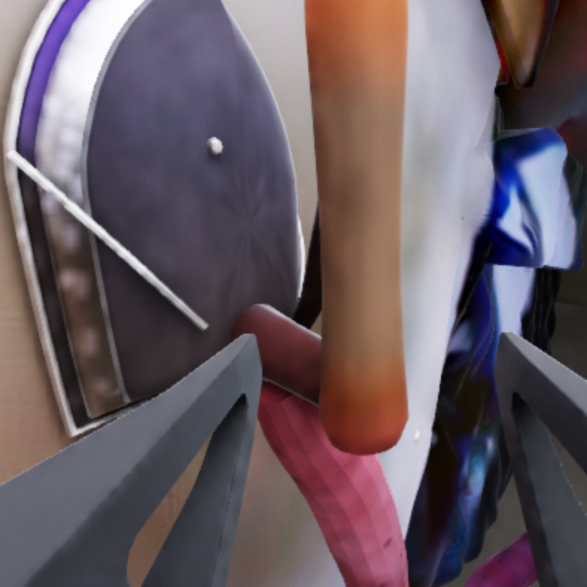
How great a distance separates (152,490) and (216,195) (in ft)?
0.50

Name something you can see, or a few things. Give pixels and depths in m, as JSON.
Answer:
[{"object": "blue-white cloth", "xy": [538, 178], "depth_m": 0.633}, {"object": "dark grey iron", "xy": [96, 127], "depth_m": 0.190}]

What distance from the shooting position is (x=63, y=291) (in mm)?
206

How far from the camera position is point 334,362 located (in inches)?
6.90

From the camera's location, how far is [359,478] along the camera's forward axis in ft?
0.82

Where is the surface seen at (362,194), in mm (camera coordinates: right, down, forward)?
(25, -35, 156)

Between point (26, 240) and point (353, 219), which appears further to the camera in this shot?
point (26, 240)

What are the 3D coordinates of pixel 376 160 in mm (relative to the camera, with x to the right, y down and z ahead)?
(29, -46, 153)

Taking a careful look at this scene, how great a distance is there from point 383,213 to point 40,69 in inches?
5.78

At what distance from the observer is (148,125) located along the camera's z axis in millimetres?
187

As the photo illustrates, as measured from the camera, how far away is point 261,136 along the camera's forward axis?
0.711ft

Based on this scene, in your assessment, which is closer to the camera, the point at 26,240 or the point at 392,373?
the point at 392,373

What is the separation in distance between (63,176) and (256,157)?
0.08 meters

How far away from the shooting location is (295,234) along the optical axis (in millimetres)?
248

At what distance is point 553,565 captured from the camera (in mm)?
80

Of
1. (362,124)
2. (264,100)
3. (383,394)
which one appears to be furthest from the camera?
(264,100)

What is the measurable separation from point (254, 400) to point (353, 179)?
0.273ft

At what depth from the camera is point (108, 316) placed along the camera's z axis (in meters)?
0.21
